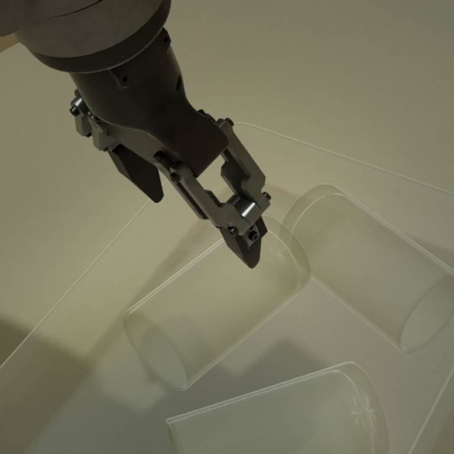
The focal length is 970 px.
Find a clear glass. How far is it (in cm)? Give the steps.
Pixel: (204, 331)
Edges: (142, 361), (294, 235)
Size in pixels = sqrt((294 - 142)**2 + (361 - 235)**2) = 197 px
Actual size ~ 13.1 cm
Distance = focal length * actual size / size in pixels = 970 * 13.1 / 197 = 64.5 cm
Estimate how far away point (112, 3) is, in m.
0.389
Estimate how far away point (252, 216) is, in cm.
49.5
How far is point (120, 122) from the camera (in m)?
0.462
